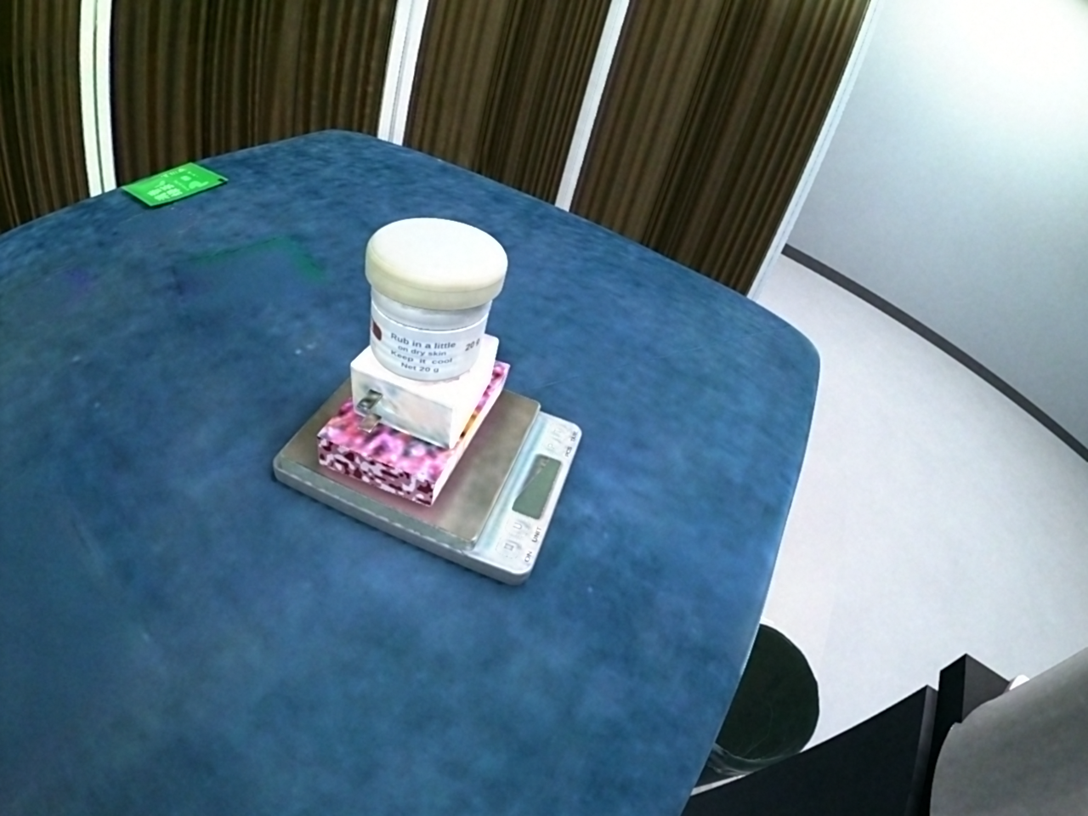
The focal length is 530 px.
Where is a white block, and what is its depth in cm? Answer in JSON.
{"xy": [437, 410], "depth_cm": 21.0}
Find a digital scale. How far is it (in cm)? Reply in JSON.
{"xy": [505, 475], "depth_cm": 24.7}
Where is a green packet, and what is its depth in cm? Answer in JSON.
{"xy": [199, 177], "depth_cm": 45.9}
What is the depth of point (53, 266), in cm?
30.6
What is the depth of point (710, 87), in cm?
92.8
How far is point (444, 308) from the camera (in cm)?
18.4
